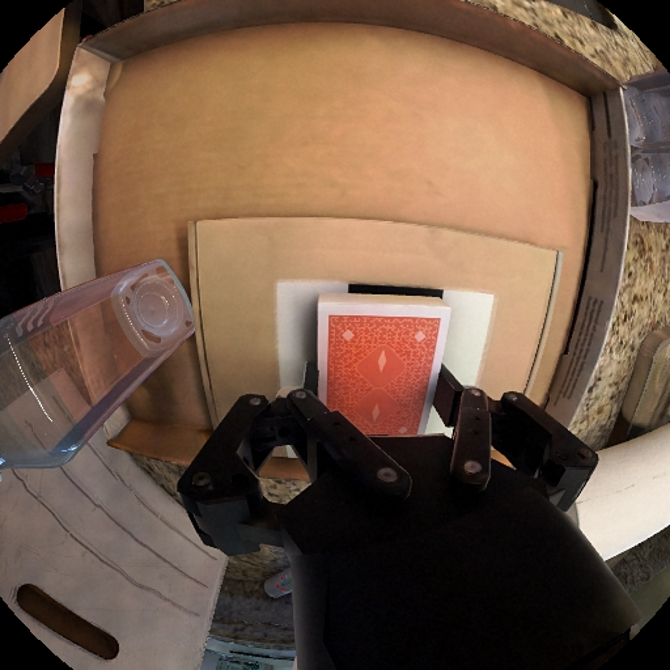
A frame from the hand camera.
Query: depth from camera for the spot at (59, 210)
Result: about 4.7 inches
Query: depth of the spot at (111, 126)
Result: about 5.1 inches
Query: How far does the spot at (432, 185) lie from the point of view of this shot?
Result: about 6.2 inches
